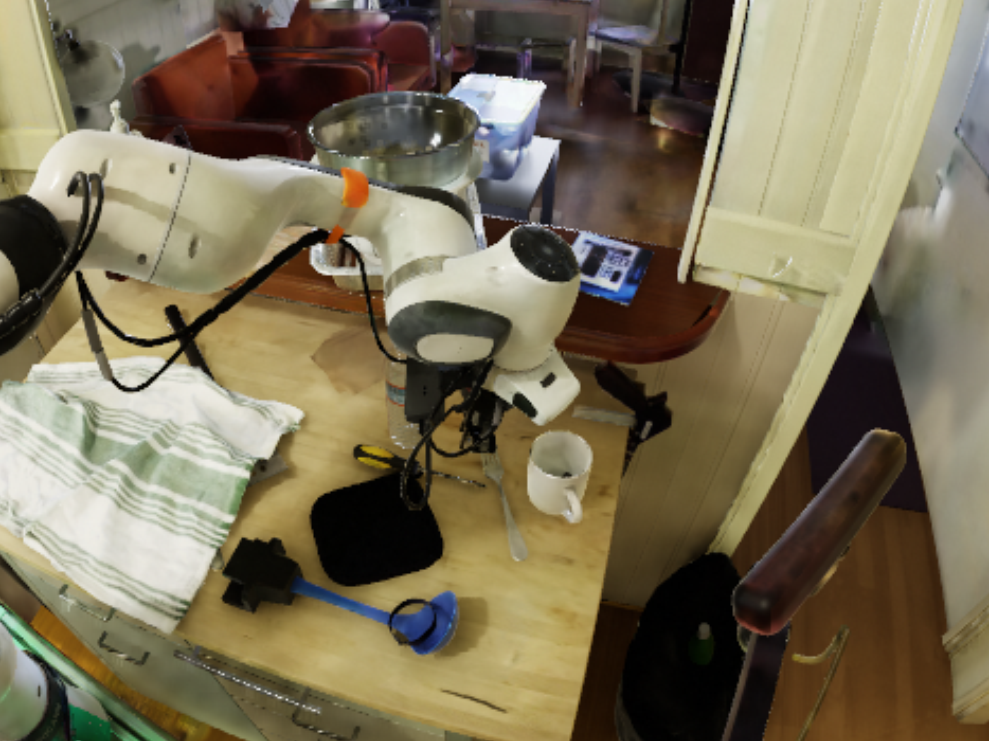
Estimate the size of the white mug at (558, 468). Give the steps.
Physical size ≈ 11.3 cm
Edges: (550, 514), (565, 432)
Size in the image = sqrt((565 - 550)^2 + (514 - 432)^2) = 83 px
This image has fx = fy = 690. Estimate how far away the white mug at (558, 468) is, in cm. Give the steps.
Depth = focal length * physical size / size in the image = 690 * 11.3 / 83 = 93.9 cm
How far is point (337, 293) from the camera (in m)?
1.053
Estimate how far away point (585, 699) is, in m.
1.572
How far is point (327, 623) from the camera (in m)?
0.805
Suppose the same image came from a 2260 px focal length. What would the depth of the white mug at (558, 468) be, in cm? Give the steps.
Depth = focal length * physical size / size in the image = 2260 * 11.3 / 83 = 307.7 cm
